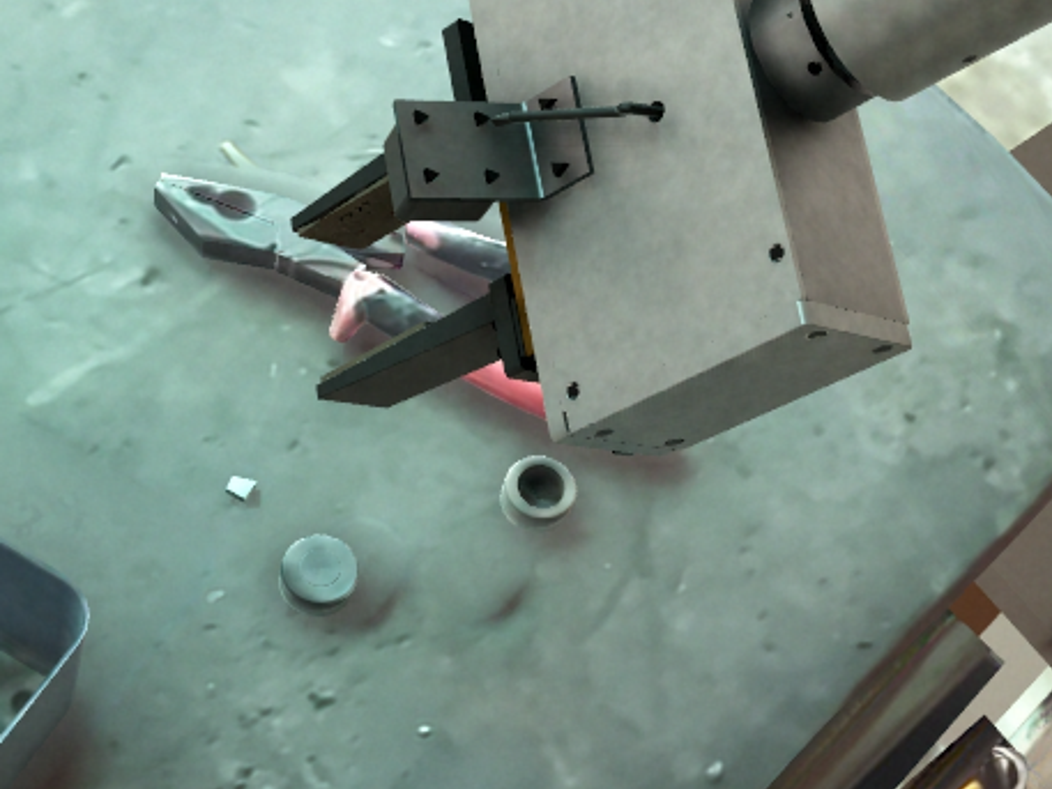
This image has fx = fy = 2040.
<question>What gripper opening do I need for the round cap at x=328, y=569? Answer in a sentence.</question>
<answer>The physical width of the round cap at x=328, y=569 comes out to 2.3 centimetres.</answer>
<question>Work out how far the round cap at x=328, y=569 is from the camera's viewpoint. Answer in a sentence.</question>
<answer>The distance between the lens and the round cap at x=328, y=569 is 61.2 centimetres.</answer>
